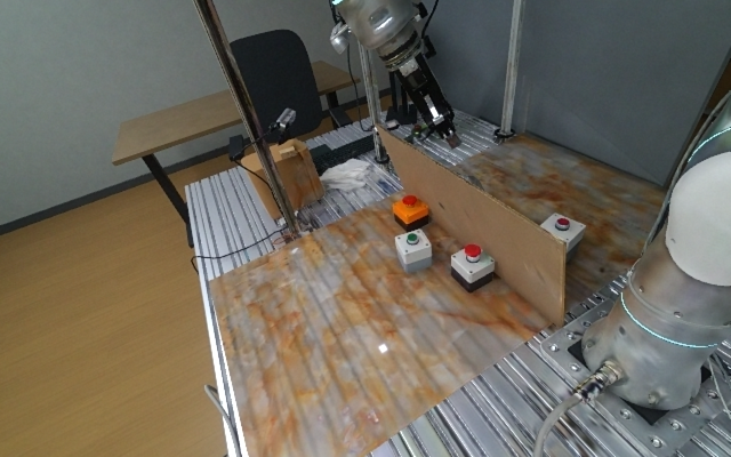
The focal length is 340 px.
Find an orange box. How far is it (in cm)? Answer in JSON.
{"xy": [404, 209], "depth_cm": 95.1}
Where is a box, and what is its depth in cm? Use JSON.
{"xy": [415, 257], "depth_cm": 81.9}
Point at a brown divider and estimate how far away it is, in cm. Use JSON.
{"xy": [540, 250], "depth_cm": 54.1}
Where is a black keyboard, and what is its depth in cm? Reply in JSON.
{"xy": [345, 153], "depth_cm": 135.3}
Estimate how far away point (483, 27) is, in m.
1.24
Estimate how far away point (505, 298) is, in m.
0.75
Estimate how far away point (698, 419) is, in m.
0.52
